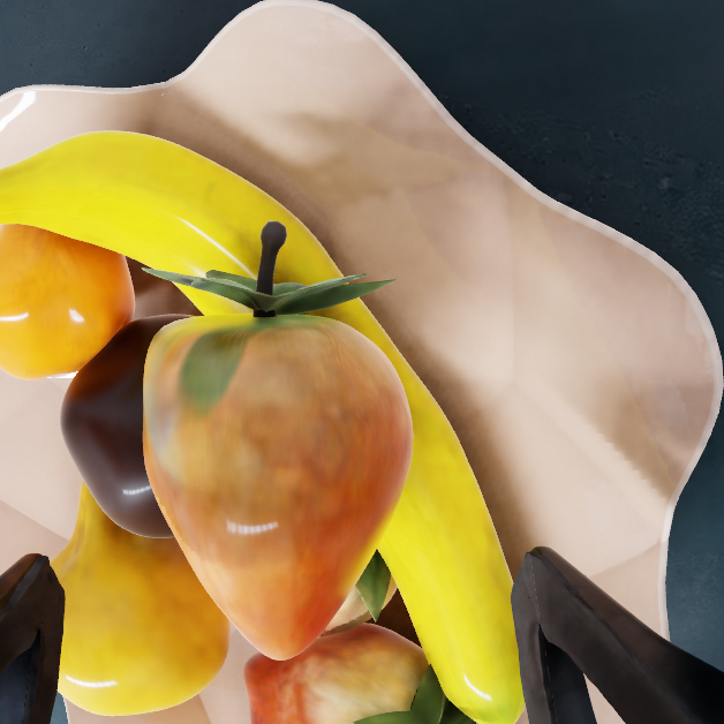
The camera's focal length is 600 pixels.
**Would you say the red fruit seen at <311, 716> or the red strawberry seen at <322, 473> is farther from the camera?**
The red fruit.

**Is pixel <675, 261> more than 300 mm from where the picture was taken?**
No.

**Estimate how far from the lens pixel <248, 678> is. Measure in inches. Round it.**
7 in.

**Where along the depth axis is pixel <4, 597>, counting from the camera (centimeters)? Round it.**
7 cm.

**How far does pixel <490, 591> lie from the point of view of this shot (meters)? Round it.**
0.13 m.

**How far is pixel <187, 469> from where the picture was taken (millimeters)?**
93 mm.

